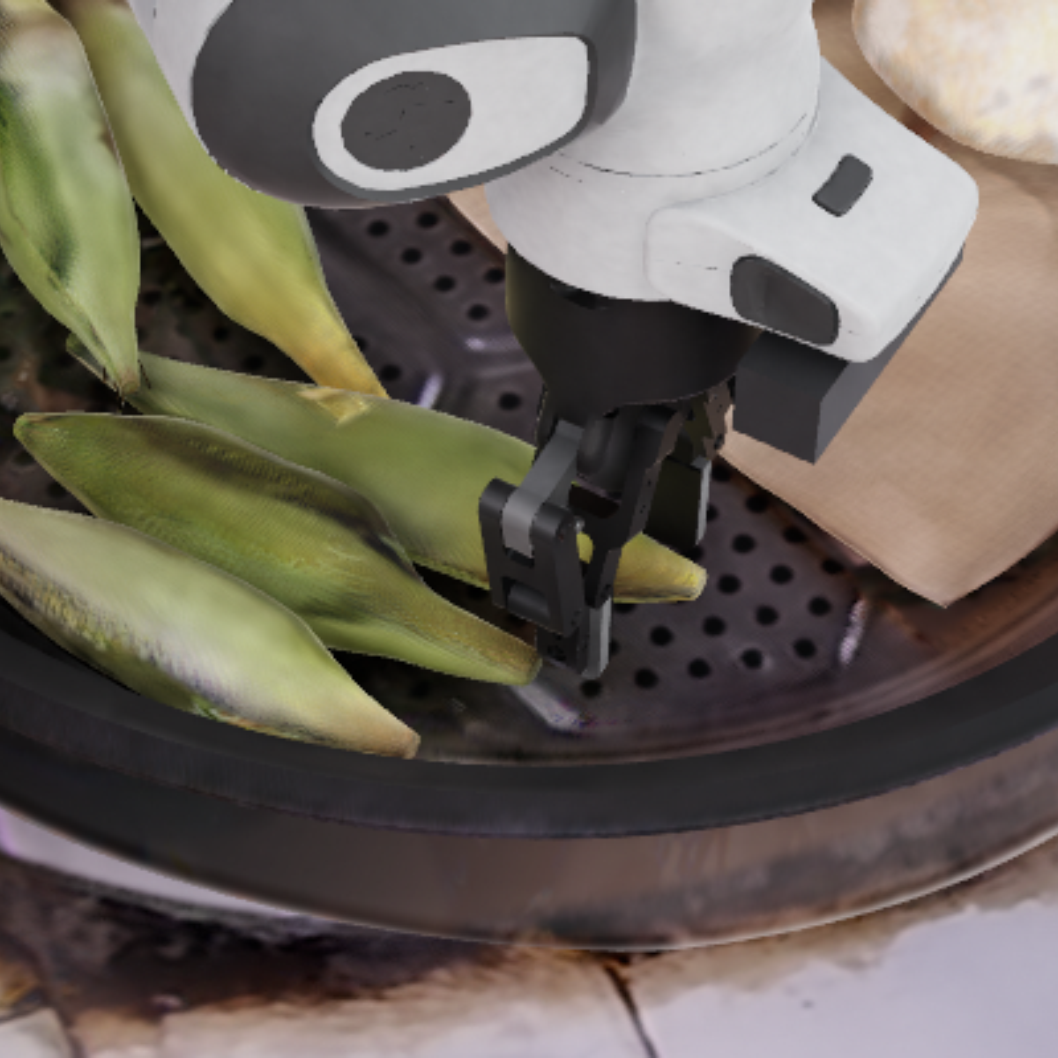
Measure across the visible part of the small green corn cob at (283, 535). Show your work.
True size ~ 17.1 cm
Edge pixels: (67, 412), (534, 678)
Apparent size = sqrt((534 - 67)**2 + (678 - 412)**2) = 537 px
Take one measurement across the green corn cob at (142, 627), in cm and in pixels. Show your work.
True size ~ 4.3 cm
Edge pixels: (117, 679), (181, 550)
Apparent size = sqrt((181 - 117)**2 + (679 - 550)**2) = 144 px
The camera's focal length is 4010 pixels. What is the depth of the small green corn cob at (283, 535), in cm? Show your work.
Depth = focal length * true size / apparent size = 4010 * 17.1 / 537 = 127.7 cm
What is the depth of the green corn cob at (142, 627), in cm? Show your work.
Depth = focal length * true size / apparent size = 4010 * 4.3 / 144 = 119.7 cm
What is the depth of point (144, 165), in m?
1.312
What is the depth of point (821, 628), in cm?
124.8
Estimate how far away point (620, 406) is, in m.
1.117
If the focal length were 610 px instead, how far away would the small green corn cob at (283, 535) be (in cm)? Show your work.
Depth = focal length * true size / apparent size = 610 * 17.1 / 537 = 19.4 cm
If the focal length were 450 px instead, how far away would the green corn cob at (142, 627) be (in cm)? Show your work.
Depth = focal length * true size / apparent size = 450 * 4.3 / 144 = 13.4 cm
